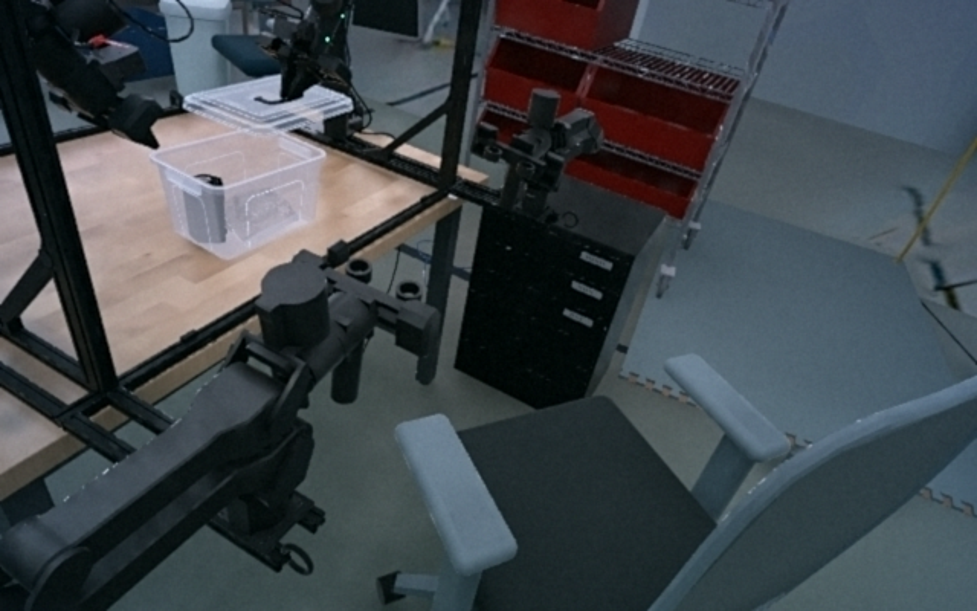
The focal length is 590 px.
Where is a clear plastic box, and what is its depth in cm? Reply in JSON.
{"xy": [286, 184], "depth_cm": 106.6}
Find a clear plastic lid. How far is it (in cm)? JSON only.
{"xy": [263, 101], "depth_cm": 106.3}
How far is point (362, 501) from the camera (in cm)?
154.9
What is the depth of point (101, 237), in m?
1.035
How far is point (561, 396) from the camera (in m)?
1.848
